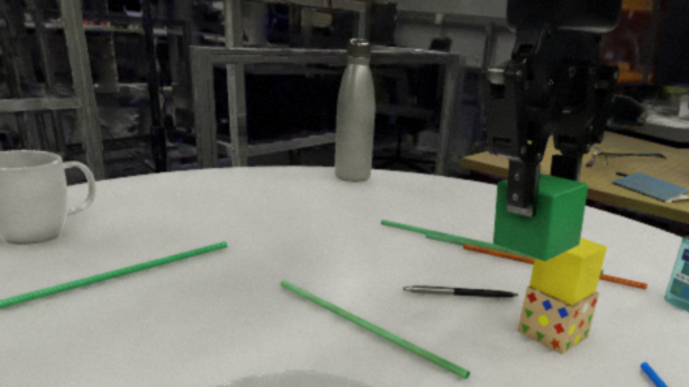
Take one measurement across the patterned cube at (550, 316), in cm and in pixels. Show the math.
Real size ~ 7.4 cm
Edges: (522, 310), (590, 325)
Size in pixels = sqrt((590 - 522)**2 + (325 - 310)**2) = 70 px
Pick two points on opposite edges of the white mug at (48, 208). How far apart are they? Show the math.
Real size ~ 11.2 cm
Edges: (48, 152), (48, 241)
Size in pixels = 241 - 152 = 89 px
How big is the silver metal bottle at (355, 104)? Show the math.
Real size ~ 22.1 cm
Edges: (352, 182), (358, 57)
Size in pixels = sqrt((358 - 352)**2 + (182 - 57)**2) = 125 px
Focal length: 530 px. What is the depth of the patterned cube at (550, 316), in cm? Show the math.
Distance = focal length * real size / size in pixels = 530 * 7.4 / 70 = 56.0 cm
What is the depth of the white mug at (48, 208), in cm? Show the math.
Distance = focal length * real size / size in pixels = 530 * 11.2 / 89 = 66.7 cm
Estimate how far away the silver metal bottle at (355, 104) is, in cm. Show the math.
Distance = focal length * real size / size in pixels = 530 * 22.1 / 125 = 93.7 cm
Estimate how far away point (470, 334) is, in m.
0.550
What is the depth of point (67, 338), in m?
0.479
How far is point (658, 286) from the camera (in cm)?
70.6
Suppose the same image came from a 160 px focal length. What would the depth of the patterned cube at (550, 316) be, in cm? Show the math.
Distance = focal length * real size / size in pixels = 160 * 7.4 / 70 = 16.9 cm
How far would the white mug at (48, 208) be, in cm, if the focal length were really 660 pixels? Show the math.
Distance = focal length * real size / size in pixels = 660 * 11.2 / 89 = 83.1 cm
